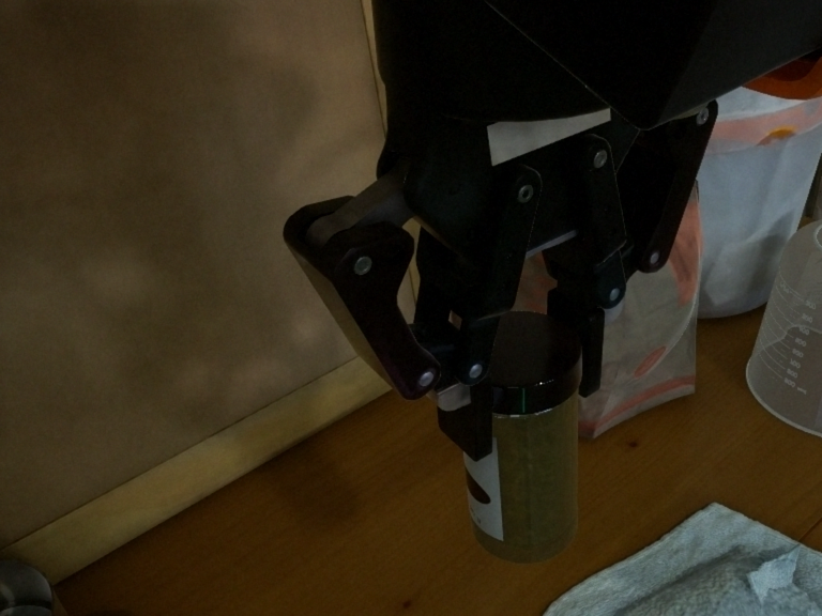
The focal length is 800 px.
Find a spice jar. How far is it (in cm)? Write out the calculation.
Pixel: (517, 489)
Edge pixels: (465, 475), (576, 475)
Size in pixels = 576 - 465 = 111 px
Actual size ≈ 4.0 cm
Distance = focal length * actual size / size in pixels = 800 * 4.0 / 111 = 28.8 cm
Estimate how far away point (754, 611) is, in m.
0.427
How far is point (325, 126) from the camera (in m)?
0.547
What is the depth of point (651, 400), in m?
0.597
